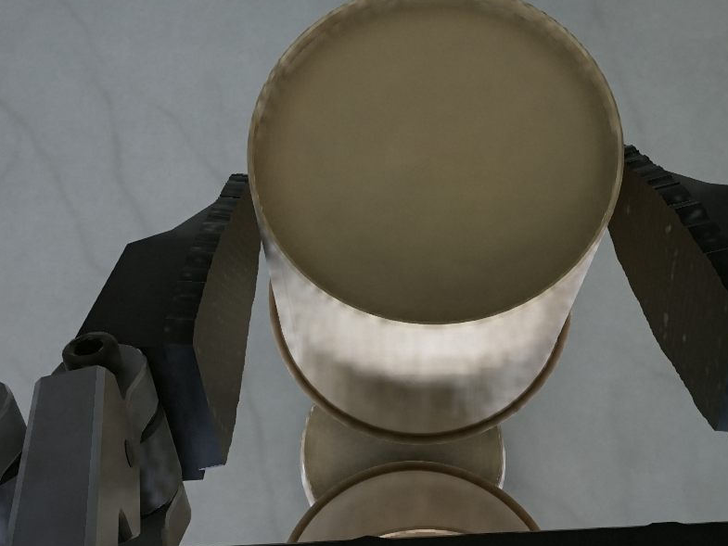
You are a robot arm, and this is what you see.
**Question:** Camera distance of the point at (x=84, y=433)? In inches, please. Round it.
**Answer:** 2 in.

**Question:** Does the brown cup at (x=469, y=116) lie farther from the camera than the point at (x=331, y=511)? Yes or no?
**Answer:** No.

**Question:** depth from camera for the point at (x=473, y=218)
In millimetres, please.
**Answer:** 104 mm.

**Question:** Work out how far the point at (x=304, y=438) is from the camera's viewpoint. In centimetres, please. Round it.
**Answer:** 19 cm.

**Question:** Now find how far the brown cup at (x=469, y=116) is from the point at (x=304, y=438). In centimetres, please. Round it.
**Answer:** 11 cm.

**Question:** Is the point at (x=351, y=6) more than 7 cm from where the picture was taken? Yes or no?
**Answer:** Yes.

